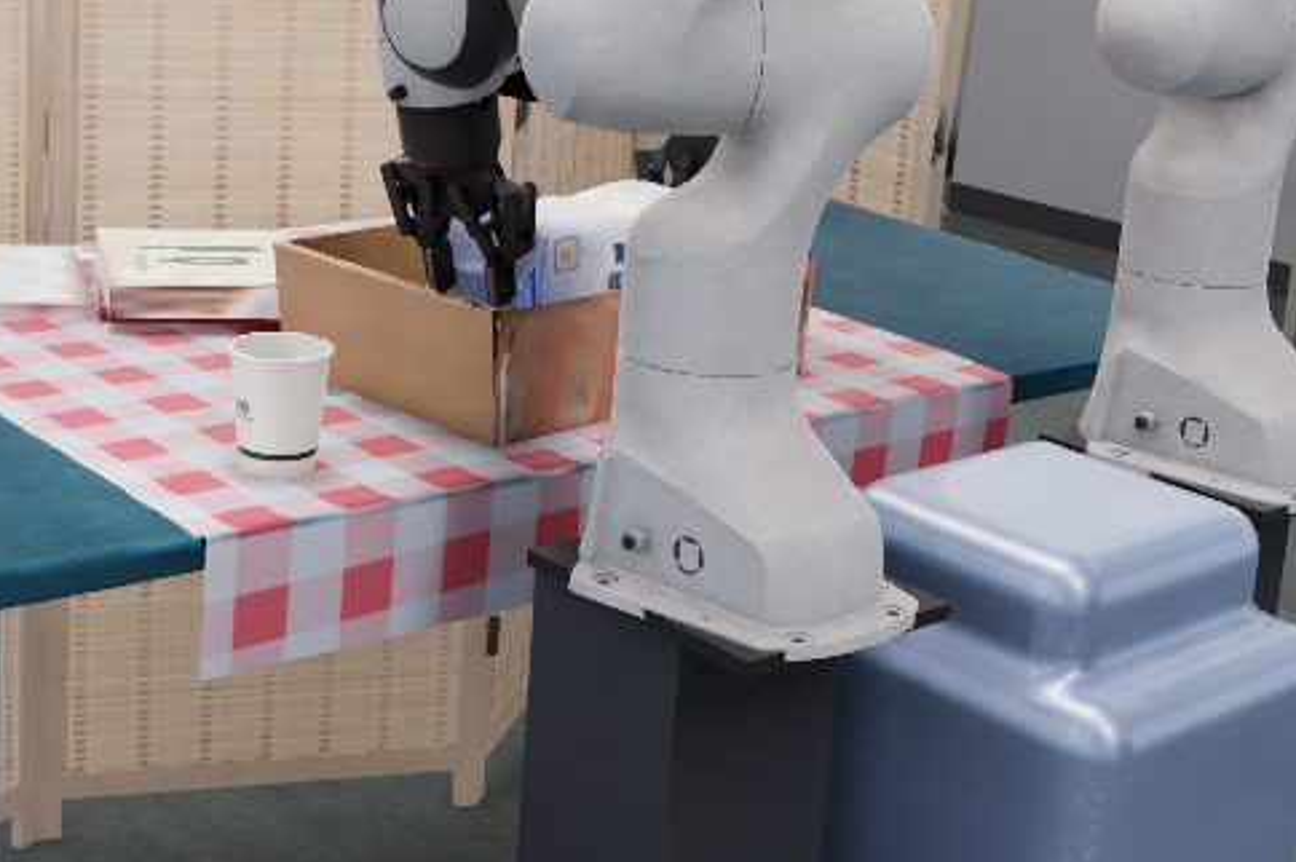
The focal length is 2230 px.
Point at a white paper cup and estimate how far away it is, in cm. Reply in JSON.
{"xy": [293, 360], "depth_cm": 157.5}
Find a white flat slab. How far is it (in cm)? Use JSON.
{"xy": [14, 274], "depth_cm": 196.8}
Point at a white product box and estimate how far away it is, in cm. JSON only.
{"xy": [127, 277], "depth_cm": 187.3}
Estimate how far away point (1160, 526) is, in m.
1.464
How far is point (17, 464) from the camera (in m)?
1.527
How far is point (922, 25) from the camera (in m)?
1.328
